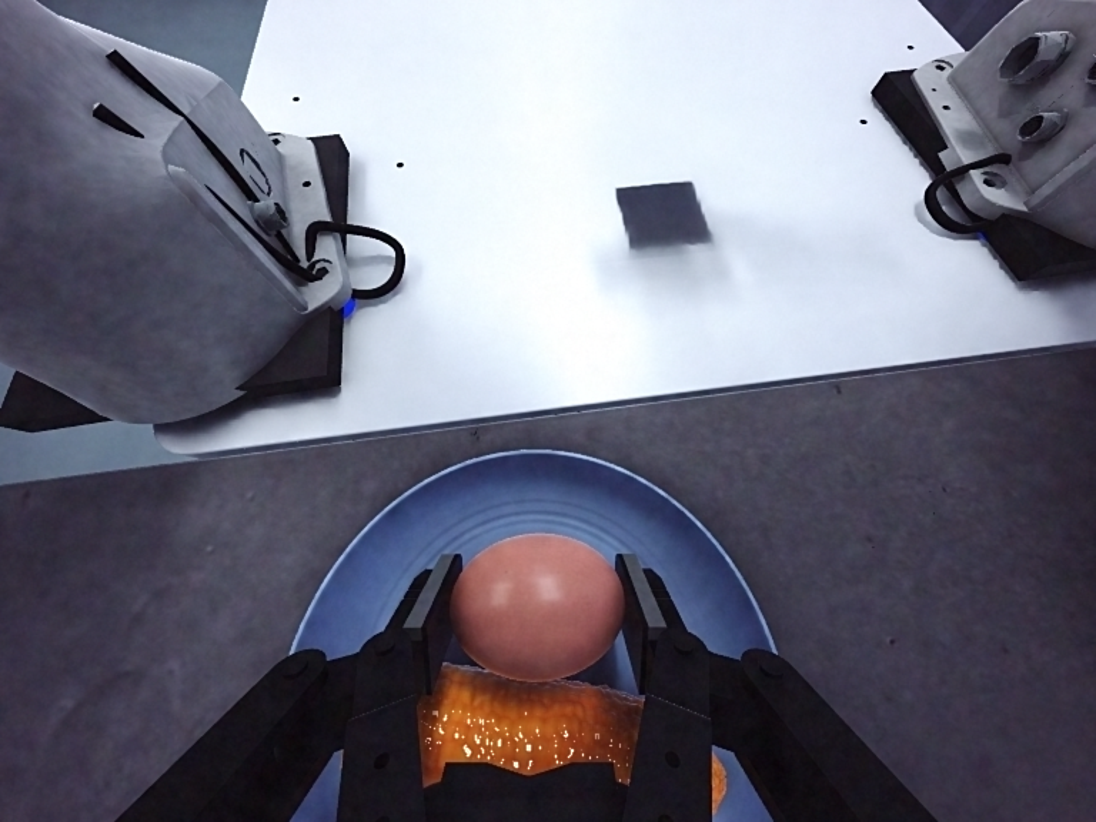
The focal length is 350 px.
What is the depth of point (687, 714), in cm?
6.6
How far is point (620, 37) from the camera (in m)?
0.329
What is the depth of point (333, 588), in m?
0.149
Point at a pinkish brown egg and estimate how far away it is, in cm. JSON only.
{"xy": [537, 631], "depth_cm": 9.7}
